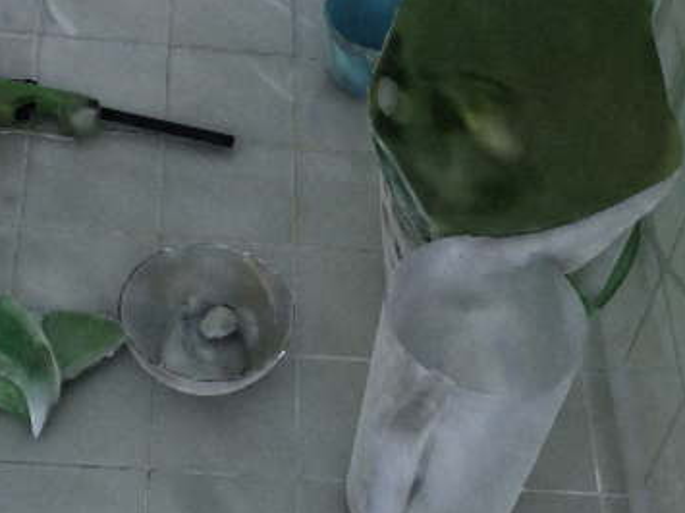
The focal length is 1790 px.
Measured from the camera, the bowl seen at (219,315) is one hundred thirty-four centimetres away.
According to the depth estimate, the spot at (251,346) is one hundred thirty-four centimetres from the camera.
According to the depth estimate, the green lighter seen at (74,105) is one hundred forty-seven centimetres from the camera.
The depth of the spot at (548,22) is one hundred twenty-nine centimetres.
